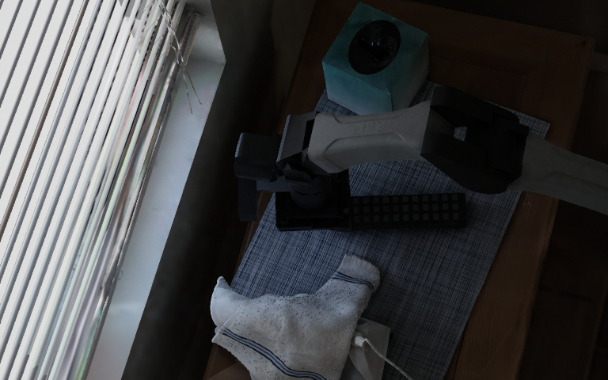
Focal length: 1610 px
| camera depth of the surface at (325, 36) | 2.43 m |
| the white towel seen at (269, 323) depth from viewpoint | 2.12 m |
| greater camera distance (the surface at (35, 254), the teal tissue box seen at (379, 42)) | the teal tissue box seen at (379, 42) |
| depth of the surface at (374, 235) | 2.31 m |
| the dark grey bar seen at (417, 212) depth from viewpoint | 2.28 m |
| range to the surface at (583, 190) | 1.96 m |
